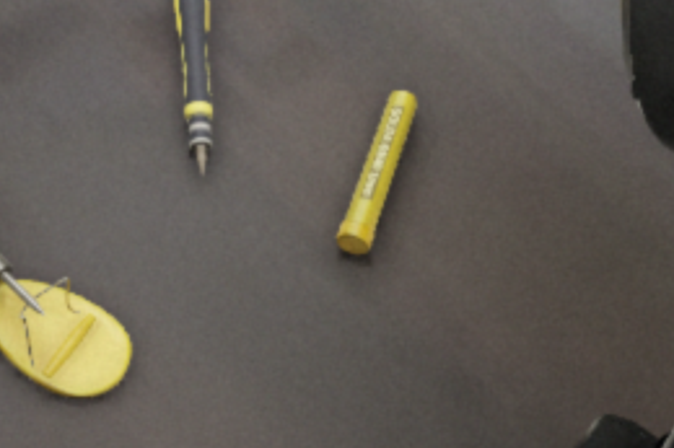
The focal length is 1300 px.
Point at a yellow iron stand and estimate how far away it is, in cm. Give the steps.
Pixel: (40, 345)
Edge pixels: (21, 372), (85, 299)
Span in the image = sqrt((85 - 21)^2 + (372 - 299)^2) = 97 px
Real span: about 3.9 cm
Distance from the camera = focal length * real span / span in the image = 1300 * 3.9 / 97 = 52.3 cm
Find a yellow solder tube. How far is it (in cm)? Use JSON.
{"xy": [400, 104], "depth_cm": 64.5}
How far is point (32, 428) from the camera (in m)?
0.521
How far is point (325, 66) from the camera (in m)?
0.668
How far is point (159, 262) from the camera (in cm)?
57.9
